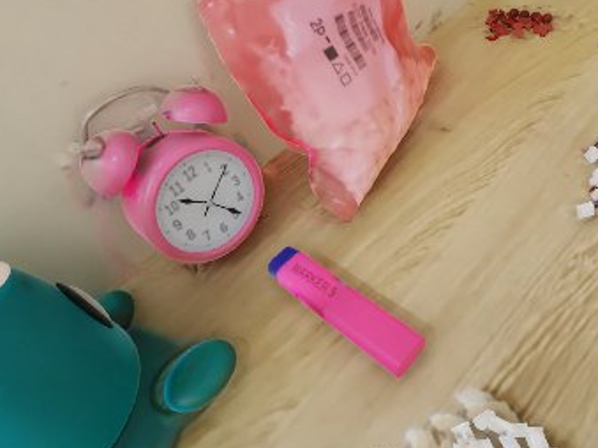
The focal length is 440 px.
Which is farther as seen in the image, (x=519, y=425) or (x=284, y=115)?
(x=284, y=115)

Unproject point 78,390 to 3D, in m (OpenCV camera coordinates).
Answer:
(-0.105, 0.080, 0.229)

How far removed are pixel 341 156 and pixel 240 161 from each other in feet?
0.233

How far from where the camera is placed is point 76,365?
0.753ft

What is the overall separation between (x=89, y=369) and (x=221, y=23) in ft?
0.691

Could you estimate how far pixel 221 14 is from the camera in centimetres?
27.3

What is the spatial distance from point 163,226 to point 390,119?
17.7 cm

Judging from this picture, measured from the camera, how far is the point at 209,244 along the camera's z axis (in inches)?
11.85

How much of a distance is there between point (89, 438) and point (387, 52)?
30.6cm

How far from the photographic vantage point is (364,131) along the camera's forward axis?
309 mm

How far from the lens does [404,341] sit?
23.0 centimetres

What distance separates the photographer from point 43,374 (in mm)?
215

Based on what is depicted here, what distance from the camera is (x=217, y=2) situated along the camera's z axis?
27.1cm

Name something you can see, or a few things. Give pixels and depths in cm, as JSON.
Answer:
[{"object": "pink highlighter", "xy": [385, 348], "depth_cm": 23.1}, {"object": "pink alarm clock", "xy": [209, 187], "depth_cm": 28.6}]

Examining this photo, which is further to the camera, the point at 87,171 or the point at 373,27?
the point at 373,27

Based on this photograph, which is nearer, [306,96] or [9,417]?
[9,417]

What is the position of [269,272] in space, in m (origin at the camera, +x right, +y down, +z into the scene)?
(-0.018, 0.031, 0.297)

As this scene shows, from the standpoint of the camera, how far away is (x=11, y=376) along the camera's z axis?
20.5cm
